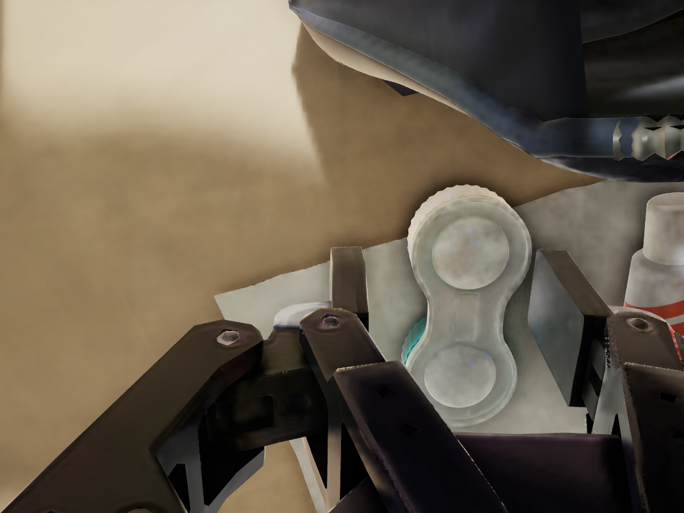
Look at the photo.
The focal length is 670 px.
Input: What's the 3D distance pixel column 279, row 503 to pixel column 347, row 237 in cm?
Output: 9.6cm
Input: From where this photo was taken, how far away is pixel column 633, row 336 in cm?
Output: 12.2cm
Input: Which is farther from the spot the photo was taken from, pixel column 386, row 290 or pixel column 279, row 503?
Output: pixel column 279, row 503
